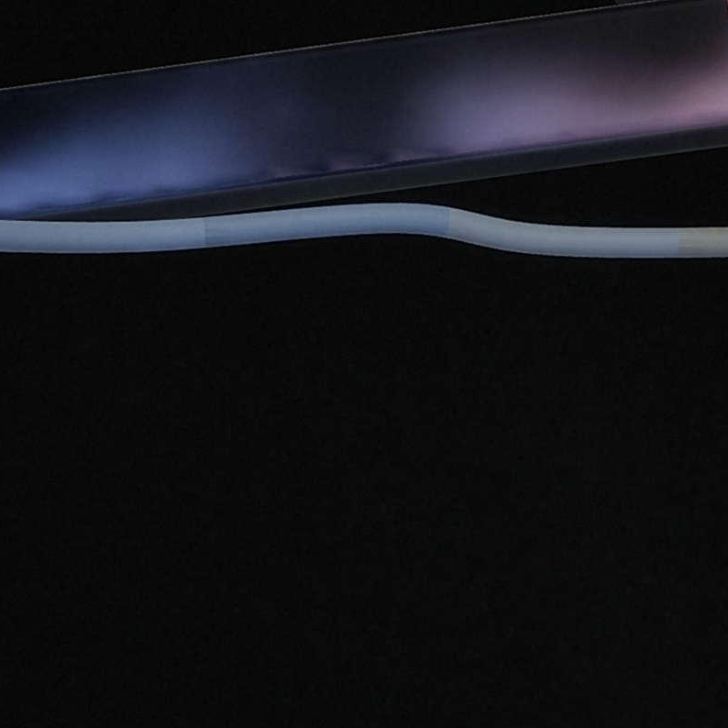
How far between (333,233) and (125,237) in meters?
0.030

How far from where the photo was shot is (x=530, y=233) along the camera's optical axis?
1.836ft

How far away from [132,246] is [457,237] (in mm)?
47

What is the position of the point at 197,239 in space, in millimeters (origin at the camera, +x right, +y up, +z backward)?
(-24, 18, -550)

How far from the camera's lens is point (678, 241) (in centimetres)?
56.2

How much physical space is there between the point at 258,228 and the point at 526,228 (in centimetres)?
3.9

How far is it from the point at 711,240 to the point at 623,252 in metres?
0.013

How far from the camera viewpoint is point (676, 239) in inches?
22.13

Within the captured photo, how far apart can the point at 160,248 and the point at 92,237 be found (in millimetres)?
11

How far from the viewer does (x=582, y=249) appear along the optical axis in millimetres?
561

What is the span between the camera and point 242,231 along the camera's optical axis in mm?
551

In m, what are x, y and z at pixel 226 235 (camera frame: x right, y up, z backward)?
(-0.019, 0.018, -0.551)

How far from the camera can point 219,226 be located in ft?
1.807

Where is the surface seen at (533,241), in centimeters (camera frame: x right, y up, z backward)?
(2.4, 1.8, -56.0)

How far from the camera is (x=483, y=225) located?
1.831 ft

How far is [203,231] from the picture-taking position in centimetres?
55.0

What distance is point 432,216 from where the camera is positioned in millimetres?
556
